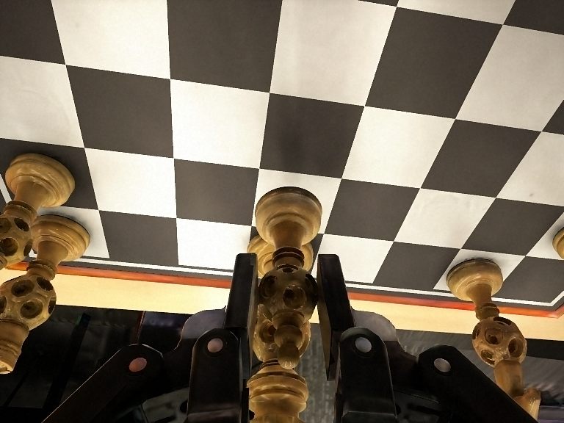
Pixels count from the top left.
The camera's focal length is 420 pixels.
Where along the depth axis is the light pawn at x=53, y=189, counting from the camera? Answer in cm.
19.1 centimetres
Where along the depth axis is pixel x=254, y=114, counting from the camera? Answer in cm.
17.7 centimetres
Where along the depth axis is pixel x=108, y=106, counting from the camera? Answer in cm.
17.4 centimetres
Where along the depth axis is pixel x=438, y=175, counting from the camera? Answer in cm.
20.0 centimetres
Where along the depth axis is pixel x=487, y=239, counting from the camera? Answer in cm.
23.1 centimetres
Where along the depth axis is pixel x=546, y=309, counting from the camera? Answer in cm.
28.1 centimetres
